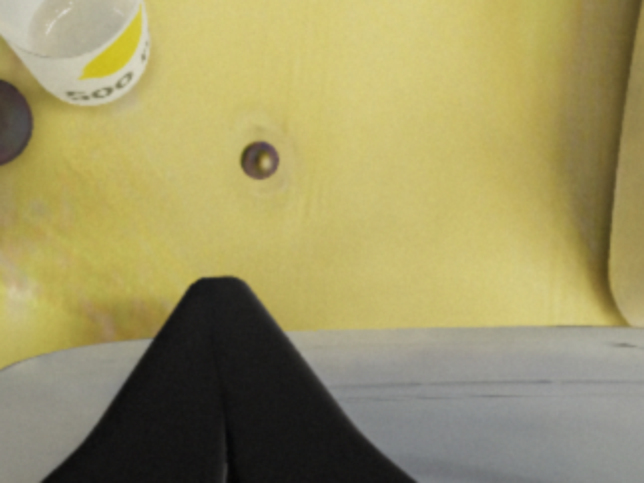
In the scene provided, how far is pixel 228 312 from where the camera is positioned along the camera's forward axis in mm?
70

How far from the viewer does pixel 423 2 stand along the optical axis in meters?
0.502

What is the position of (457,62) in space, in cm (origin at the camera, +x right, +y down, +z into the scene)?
(6.8, -9.1, 50.0)

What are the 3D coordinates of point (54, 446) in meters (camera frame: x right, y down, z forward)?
(-0.046, 0.035, 0.159)

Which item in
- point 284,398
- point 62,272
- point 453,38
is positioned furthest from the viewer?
point 453,38

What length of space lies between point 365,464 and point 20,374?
20.5 cm

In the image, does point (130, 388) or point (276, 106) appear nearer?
point (130, 388)

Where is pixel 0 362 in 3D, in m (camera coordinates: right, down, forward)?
(-0.161, 0.060, 0.459)

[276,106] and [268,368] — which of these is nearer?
[268,368]

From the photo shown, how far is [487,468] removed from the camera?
0.136 m

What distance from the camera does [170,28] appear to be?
0.489 metres

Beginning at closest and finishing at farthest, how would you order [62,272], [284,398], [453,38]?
1. [284,398]
2. [62,272]
3. [453,38]

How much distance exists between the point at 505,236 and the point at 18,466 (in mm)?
371

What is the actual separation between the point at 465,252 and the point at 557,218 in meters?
0.049

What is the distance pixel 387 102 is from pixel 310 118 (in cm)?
4.0

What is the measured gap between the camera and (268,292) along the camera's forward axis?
476 millimetres

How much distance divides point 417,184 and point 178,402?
17.39 inches

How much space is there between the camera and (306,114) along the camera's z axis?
48.9 centimetres

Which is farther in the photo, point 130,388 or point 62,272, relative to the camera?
point 62,272

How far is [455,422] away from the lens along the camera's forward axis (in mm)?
161

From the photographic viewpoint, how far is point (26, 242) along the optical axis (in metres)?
0.468

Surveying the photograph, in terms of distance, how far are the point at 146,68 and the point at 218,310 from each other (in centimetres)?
43.3

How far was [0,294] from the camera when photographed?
0.463 meters
